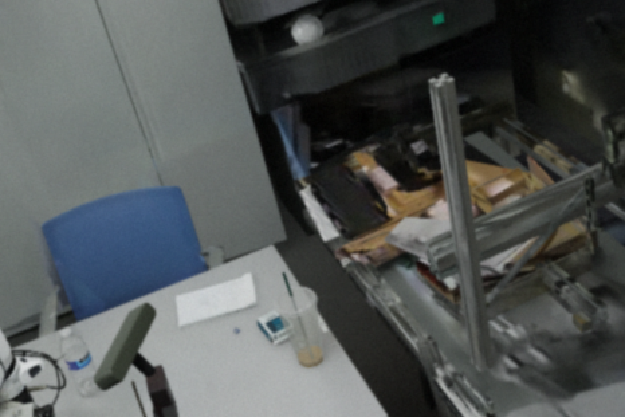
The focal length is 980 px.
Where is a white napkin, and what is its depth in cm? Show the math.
Pixel: (244, 299)
Endpoints: (178, 313), (254, 289)
Apparent size = √((254 − 178)² + (313 − 289)²) = 80 px
True size ≈ 21.3 cm
Distance from the camera = focal length × true size ÷ apparent size = 980 × 21.3 ÷ 80 = 260.9 cm
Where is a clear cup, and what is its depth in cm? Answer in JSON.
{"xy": [298, 329], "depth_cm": 223.2}
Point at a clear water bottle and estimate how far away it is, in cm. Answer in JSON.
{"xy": [78, 347], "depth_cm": 235.1}
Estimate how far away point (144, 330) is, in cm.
154.2
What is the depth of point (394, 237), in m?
2.47
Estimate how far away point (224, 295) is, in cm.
261.9
